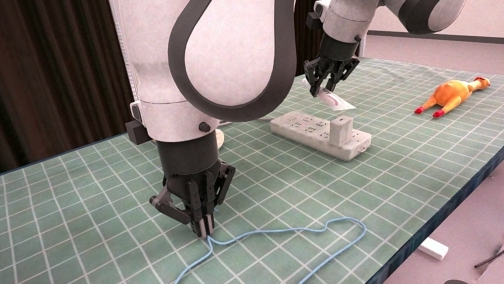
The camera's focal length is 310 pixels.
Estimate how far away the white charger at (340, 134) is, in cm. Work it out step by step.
Physical span ≈ 6.5 cm
Endpoints: (339, 147), (342, 115)
Span in the image = √((342 − 339)² + (147 − 115)²) = 32 px
Distance from the camera = focal length × physical span ÷ span in the image = 310 × 6.5 ÷ 32 = 63.0 cm
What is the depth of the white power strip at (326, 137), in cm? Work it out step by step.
Physical span ≈ 23.0 cm
Endpoints: (270, 120), (365, 149)
Span in the image = √((365 − 270)² + (149 − 120)²) = 99 px
Distance from the camera = focal length × physical span ÷ span in the image = 310 × 23.0 ÷ 99 = 72.0 cm
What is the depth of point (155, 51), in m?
0.302
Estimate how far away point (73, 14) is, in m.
0.820
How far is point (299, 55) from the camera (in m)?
1.674
